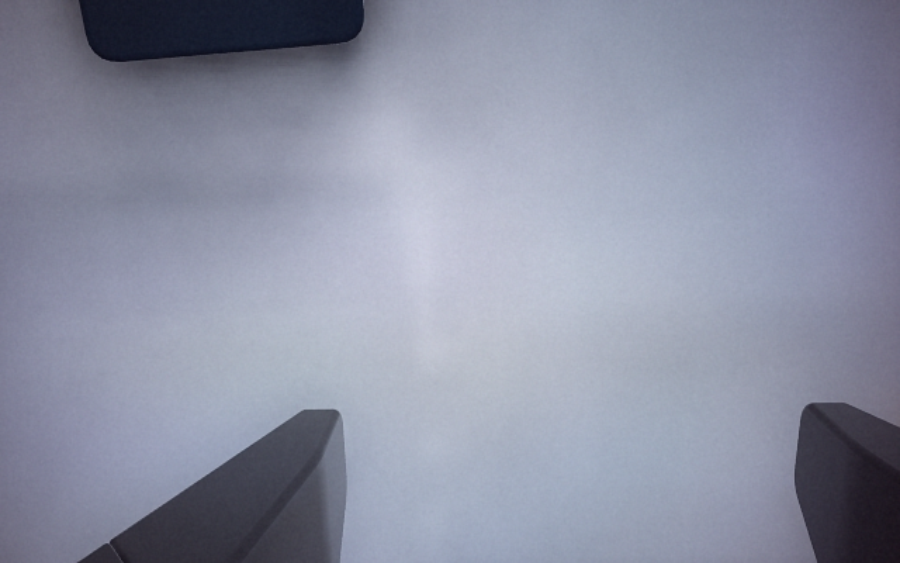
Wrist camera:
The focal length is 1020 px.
Operator: Determine if the end effector, advanced 2cm along its pointing direction, would still be short of the spot at pixel (x=786, y=505).
Robot: yes
Operator: How far must I translate sideways so my jaws align with the spot at pixel (x=639, y=21)?
Robot: 1.1cm right
Operator: Along the gripper's own up/down axis, how far is the spot at pixel (x=786, y=505) from the gripper's pointing line?
Robot: 3.5cm down
Operator: Do we move right or left to line up with the spot at pixel (x=786, y=505)?
Robot: right
